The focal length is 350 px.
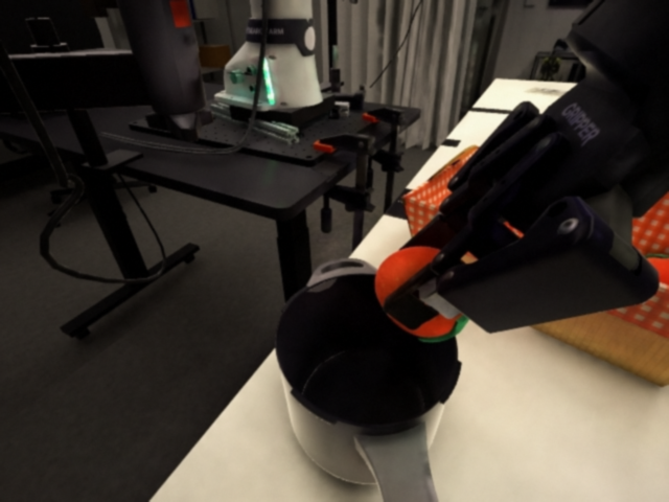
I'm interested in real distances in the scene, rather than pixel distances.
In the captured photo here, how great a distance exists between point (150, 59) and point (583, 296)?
0.660 feet

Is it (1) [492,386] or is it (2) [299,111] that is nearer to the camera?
(1) [492,386]

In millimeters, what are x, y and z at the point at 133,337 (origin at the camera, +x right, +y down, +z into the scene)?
(-776, 332, 1356)

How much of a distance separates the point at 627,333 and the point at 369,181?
62.1cm

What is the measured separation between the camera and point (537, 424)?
0.258 metres

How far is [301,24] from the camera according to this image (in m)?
0.606

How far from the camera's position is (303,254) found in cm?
93.8

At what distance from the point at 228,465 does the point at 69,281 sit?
1823mm

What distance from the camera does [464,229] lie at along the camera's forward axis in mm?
148

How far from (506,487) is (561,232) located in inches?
8.23

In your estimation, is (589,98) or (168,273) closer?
(589,98)

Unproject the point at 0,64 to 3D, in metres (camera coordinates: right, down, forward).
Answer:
(-0.139, -0.078, 0.147)

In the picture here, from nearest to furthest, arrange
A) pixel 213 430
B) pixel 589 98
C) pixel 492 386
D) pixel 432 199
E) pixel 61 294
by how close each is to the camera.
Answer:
pixel 589 98 → pixel 213 430 → pixel 492 386 → pixel 432 199 → pixel 61 294

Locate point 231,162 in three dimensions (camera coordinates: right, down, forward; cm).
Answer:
(-17.4, -14.9, 59.4)

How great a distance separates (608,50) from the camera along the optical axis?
101mm

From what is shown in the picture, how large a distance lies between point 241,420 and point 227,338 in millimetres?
1149

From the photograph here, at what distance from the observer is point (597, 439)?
0.813 feet

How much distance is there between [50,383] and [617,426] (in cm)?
153.5

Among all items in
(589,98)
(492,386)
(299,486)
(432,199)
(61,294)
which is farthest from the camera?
(61,294)

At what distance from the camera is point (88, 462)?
98.3 centimetres

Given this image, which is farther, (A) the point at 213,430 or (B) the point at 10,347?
(B) the point at 10,347

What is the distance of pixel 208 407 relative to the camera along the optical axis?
43.80 inches

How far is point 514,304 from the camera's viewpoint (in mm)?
115
